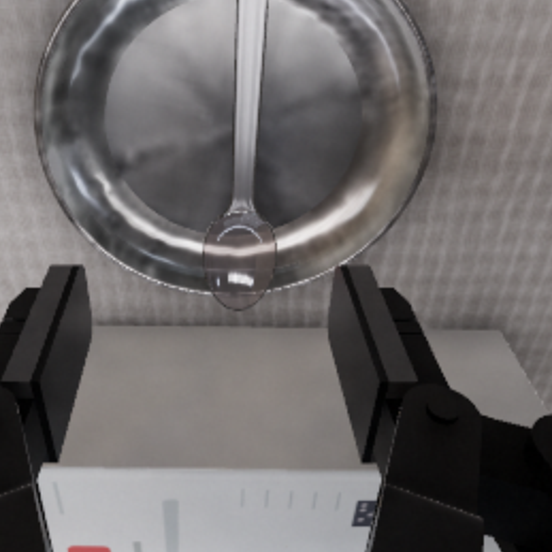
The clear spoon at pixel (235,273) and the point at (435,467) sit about 159 mm from each other.
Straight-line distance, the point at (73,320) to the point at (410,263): 178 mm.
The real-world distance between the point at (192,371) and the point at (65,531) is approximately 81 mm.
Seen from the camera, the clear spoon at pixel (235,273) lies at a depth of 239 mm.
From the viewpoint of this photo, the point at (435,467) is 88 mm away.
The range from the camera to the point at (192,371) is 249 mm.
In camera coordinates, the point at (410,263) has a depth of 263 mm.
